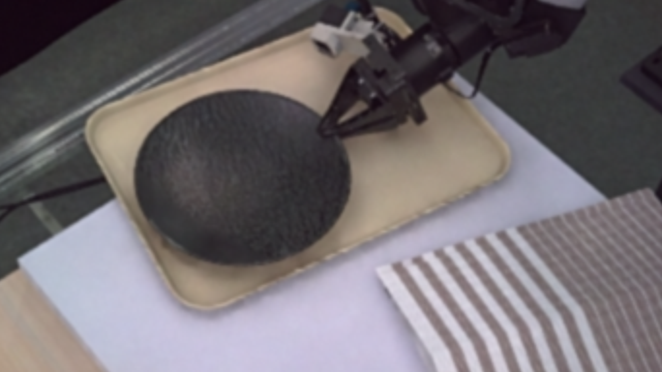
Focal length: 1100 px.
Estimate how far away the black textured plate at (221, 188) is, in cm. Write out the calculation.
Actual size ≈ 20.9 cm
Edges: (134, 178), (351, 178)
Size in the image = 351 − 134 = 217 px
Depth = focal length × actual size / size in the image = 1100 × 20.9 / 217 = 105.9 cm
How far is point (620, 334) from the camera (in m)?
0.99
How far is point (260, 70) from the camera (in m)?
1.19
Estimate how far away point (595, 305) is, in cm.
99.5
